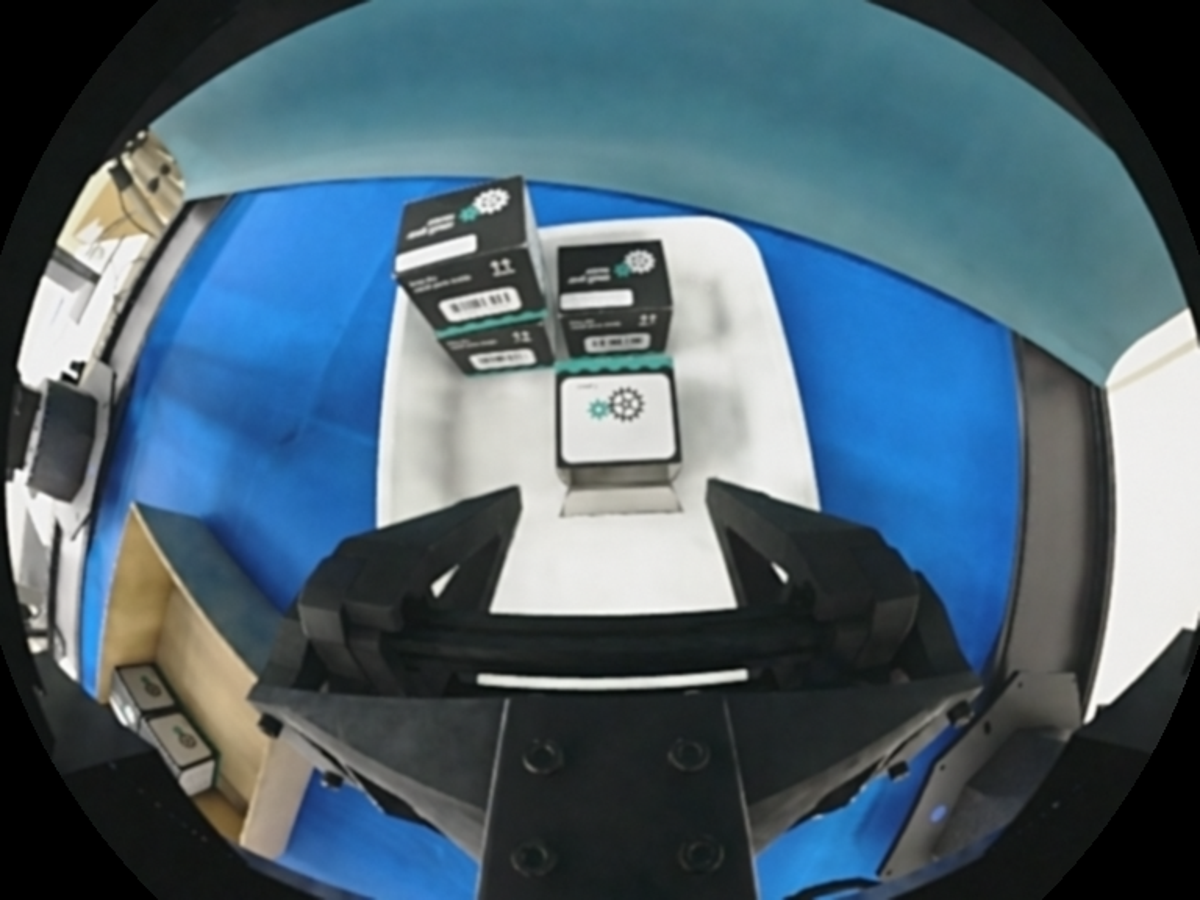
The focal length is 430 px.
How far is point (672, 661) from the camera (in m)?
0.081
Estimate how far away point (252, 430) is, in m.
0.268
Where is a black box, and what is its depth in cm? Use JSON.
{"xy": [599, 466], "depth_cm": 19.6}
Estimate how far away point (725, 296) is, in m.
0.255
